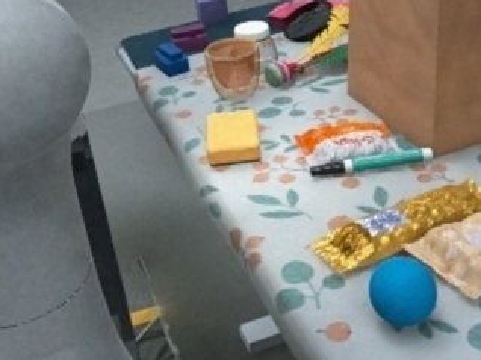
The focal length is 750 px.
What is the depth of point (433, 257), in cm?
73.4
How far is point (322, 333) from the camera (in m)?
0.677
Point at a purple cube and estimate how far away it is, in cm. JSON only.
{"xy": [212, 8], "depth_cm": 140.5}
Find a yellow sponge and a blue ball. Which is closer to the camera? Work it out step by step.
Yellow sponge: at (233, 148), depth: about 94.1 cm
Blue ball: at (397, 288), depth: about 64.3 cm
Comparison: 64.3 < 94.1
Closer to the camera: blue ball
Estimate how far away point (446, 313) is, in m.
0.680
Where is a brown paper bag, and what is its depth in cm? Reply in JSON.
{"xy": [407, 56], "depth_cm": 91.8}
